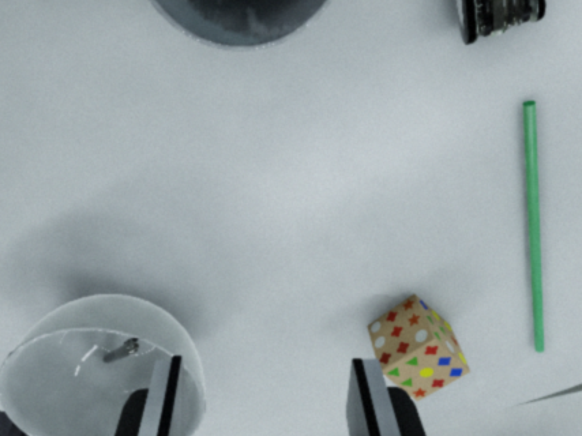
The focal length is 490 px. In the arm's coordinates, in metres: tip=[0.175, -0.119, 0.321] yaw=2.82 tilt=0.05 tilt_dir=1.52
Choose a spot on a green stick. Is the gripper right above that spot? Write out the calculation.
Green stick: at (530, 121)
Going straight down, the gripper lands at: (258, 99)
Offset right in the image: about 0.185 m
Offset up in the image: about -0.013 m
Image right, in the arm's axes = (cos(yaw), sin(yaw)) = (cos(2.82), sin(2.82)) = (-0.949, 0.316)
Image up, in the arm's axes = (-sin(yaw), cos(yaw)) = (-0.316, -0.949)
Move = offset right * image right + offset up * image up = 0.185 * (-0.949, 0.316) + (-0.013) * (-0.316, -0.949) = (-0.171, 0.071) m
New position = tip + move = (0.175, -0.119) + (-0.171, 0.071) = (0.004, -0.048) m
Length of the move = sqrt((-0.171)^2 + 0.071^2) = 0.185 m
Lined up (within 0.02 m)? 0.185 >= 0.02, so no
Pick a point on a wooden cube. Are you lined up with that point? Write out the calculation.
Wooden cube: at (415, 338)
Going straight down, the gripper lands at: (258, 99)
Offset right in the image: about 0.125 m
Offset up in the image: about -0.181 m
Image right, in the arm's axes = (cos(yaw), sin(yaw)) = (cos(2.82), sin(2.82)) = (-0.949, 0.316)
Image up, in the arm's axes = (-sin(yaw), cos(yaw)) = (-0.316, -0.949)
Move = offset right * image right + offset up * image up = 0.125 * (-0.949, 0.316) + (-0.181) * (-0.316, -0.949) = (-0.061, 0.211) m
New position = tip + move = (0.175, -0.119) + (-0.061, 0.211) = (0.114, 0.092) m
Length of the move = sqrt((-0.061)^2 + 0.211^2) = 0.220 m
Lined up (within 0.02 m)? 0.220 >= 0.02, so no
